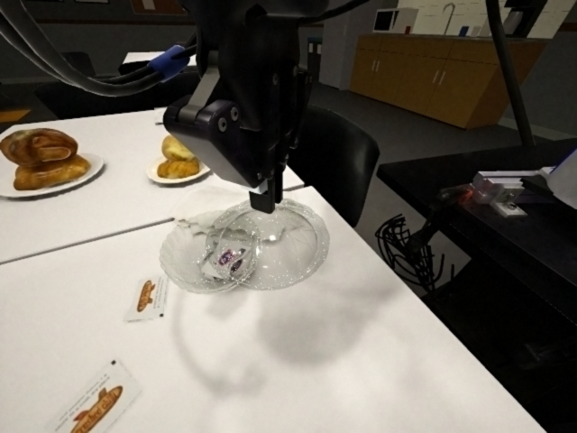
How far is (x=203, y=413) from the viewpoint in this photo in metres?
0.194

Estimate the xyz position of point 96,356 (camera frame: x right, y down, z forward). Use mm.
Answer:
(-204, 149, 226)

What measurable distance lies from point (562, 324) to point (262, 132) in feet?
1.362

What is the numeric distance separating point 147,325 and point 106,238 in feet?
0.624

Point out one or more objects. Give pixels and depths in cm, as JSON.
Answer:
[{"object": "packet", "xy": [113, 386], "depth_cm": 20.6}, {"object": "white plate", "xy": [7, 177], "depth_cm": 46.5}, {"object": "large brown bread", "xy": [21, 153], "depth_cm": 41.0}, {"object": "clear lid", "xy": [258, 247], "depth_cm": 18.7}]

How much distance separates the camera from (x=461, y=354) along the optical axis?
23.1 cm

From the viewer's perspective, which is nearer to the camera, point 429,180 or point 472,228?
point 472,228

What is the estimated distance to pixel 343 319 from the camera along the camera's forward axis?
0.844ft

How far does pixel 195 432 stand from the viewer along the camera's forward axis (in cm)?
18.5

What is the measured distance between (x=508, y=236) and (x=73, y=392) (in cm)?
58.2

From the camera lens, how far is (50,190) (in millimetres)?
428

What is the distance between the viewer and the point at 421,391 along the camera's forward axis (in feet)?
0.681

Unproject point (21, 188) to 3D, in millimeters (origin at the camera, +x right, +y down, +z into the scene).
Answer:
(-538, -57, 429)

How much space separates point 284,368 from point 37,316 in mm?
303

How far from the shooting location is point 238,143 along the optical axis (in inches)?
4.20

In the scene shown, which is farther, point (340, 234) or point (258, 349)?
point (340, 234)

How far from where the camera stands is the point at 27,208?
40.5 centimetres
